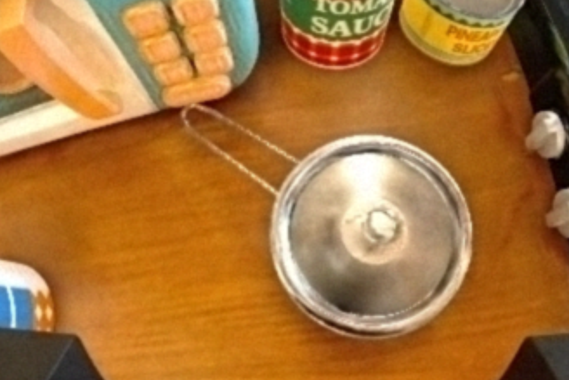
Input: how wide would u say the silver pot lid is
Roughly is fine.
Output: 0.10m
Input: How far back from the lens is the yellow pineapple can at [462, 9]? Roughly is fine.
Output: 0.21m
